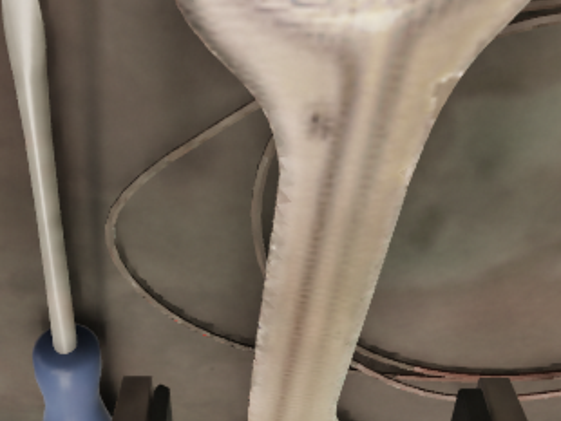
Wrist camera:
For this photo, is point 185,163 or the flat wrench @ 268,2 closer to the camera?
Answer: flat wrench @ 268,2
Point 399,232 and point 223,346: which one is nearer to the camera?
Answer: point 399,232
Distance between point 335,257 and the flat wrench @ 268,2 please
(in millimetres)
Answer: 54
